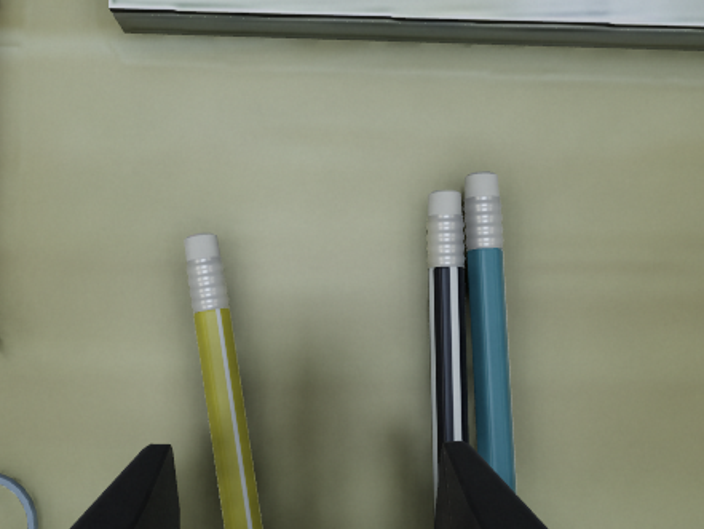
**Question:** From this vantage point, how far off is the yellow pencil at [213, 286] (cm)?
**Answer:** 16.7 cm

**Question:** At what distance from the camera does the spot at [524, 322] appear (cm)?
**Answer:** 17.5 cm

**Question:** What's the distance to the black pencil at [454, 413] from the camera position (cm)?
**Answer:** 16.6 cm

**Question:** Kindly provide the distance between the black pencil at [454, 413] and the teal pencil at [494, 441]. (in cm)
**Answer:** 0.9 cm

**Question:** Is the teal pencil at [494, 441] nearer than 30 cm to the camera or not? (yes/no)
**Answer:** Yes

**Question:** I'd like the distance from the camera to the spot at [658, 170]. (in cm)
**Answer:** 17.9 cm

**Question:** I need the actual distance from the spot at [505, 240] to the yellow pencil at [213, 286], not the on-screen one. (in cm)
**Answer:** 5.9 cm

